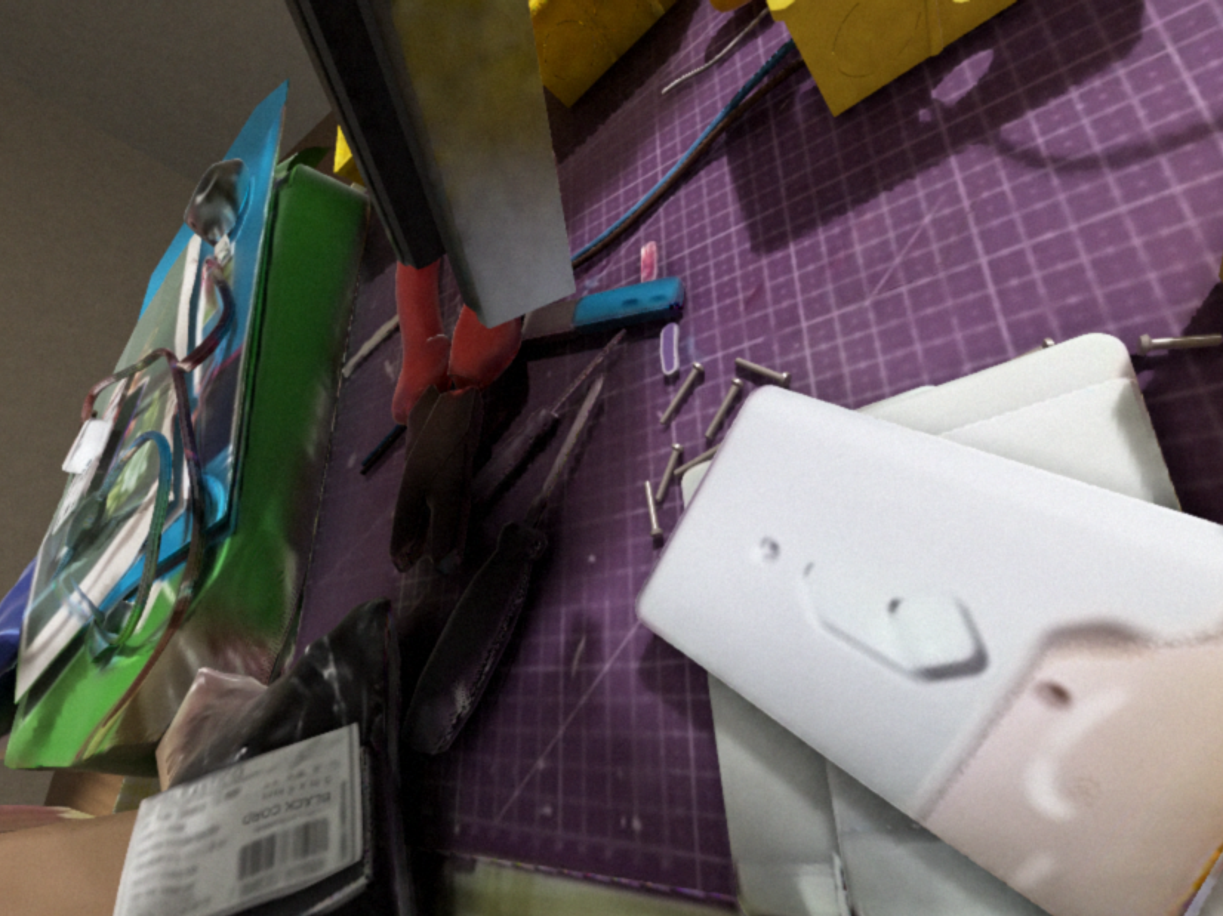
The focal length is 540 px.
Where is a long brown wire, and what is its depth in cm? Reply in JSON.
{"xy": [193, 453], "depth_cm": 26.0}
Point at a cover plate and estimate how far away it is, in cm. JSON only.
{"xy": [1115, 642], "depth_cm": 9.5}
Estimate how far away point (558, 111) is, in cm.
28.2
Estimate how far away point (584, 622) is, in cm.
18.4
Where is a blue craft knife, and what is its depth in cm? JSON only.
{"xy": [567, 323], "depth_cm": 21.9}
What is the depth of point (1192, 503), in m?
0.109
